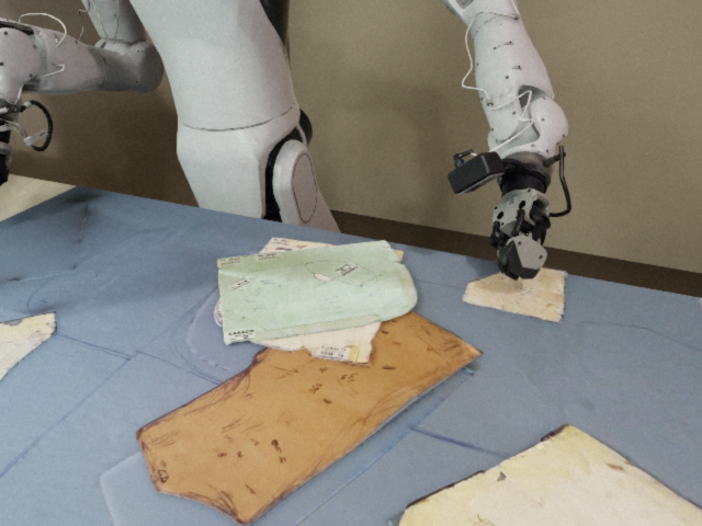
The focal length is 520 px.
- Compare the surface at (663,398) with the surface at (293,180): which one is closer to the camera?
- The surface at (663,398)
- How much distance separates the camera from the surface at (274,460)? Round it. Say it as you would aloud.
- Eighteen inches
- How far apart are the surface at (663,398) and the surface at (536,294) in real space, point to point? Round it. Say it as you would aloud.
- Eight inches
- what is distance of the surface at (278,47) to the camera
Round it. Say it as you would aloud.
- Thirty-five inches
